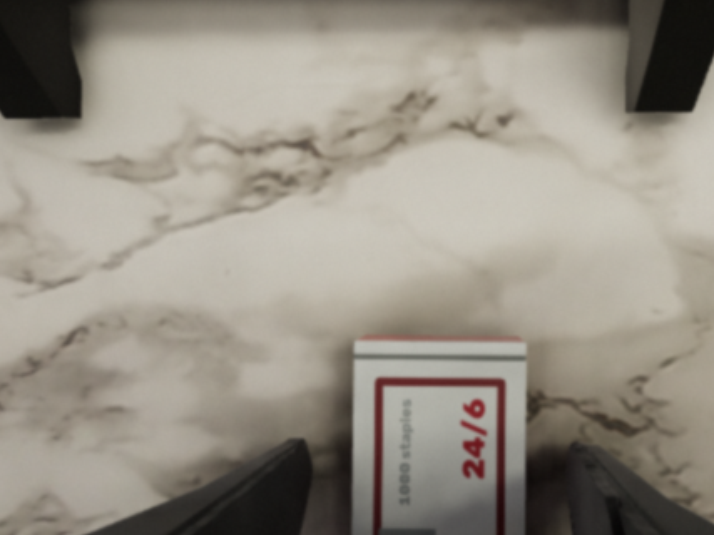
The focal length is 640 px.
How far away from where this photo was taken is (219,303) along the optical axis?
0.514ft

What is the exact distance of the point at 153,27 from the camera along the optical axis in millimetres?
160

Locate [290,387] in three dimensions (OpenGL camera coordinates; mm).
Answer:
(-15, -28, -154)

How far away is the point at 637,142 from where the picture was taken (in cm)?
14.1

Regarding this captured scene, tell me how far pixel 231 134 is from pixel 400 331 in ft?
0.20

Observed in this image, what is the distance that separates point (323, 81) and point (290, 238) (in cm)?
3.8

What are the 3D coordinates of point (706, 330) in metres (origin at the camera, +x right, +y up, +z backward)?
(0.081, -0.015, -0.138)

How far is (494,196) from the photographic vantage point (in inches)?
5.76

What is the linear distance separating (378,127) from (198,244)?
5.0 centimetres

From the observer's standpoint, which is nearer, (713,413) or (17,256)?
(713,413)

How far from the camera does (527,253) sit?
145mm

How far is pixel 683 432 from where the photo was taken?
138 mm

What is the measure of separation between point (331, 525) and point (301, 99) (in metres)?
0.10

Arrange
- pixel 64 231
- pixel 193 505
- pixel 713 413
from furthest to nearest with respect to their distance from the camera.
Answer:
pixel 64 231 → pixel 713 413 → pixel 193 505

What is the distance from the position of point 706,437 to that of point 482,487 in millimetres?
55

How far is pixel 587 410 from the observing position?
0.14 metres

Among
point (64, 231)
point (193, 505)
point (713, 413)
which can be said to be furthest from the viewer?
point (64, 231)

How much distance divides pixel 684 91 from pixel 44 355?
157 millimetres

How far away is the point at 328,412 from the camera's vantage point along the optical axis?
0.15 m

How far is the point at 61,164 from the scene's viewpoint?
0.536 feet

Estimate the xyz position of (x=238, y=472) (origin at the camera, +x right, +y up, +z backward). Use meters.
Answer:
(-0.020, -0.036, -0.118)

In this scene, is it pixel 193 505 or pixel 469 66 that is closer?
pixel 193 505
